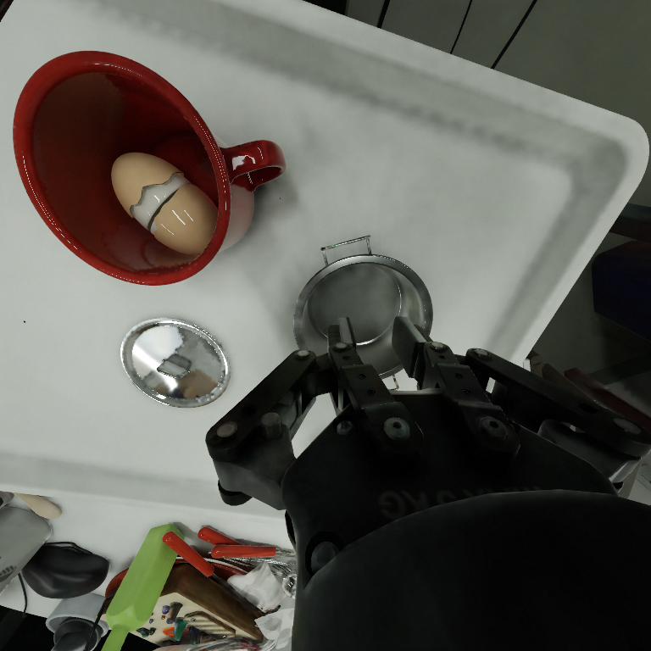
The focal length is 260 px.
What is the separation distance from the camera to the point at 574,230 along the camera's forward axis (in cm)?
19.3

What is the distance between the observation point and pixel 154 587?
1.028ft

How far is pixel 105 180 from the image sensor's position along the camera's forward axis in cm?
15.3

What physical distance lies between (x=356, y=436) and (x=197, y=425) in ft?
0.870

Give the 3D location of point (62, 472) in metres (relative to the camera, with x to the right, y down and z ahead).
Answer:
(-0.298, 0.167, 0.295)

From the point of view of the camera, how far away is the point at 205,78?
16.6 cm

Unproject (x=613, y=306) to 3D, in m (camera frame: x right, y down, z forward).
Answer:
(1.034, -0.069, 0.935)

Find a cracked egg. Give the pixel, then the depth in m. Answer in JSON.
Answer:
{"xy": [181, 203], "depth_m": 0.155}

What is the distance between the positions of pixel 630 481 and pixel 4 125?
1065 mm

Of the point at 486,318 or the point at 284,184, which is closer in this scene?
the point at 284,184

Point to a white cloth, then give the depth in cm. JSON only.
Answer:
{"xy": [252, 588], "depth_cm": 38.8}

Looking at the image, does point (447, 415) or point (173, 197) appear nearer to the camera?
point (447, 415)

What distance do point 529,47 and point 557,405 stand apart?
1.116m

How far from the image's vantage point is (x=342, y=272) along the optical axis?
0.711 ft

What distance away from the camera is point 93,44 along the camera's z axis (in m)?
0.158

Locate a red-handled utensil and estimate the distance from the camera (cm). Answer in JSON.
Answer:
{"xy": [205, 534], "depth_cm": 35.3}

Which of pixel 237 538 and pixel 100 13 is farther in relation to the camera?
pixel 237 538

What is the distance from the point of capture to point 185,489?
1.021 ft

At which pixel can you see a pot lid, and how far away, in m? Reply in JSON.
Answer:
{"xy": [203, 375], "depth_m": 0.254}

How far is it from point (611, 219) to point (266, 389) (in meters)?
0.255

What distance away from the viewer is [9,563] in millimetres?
308
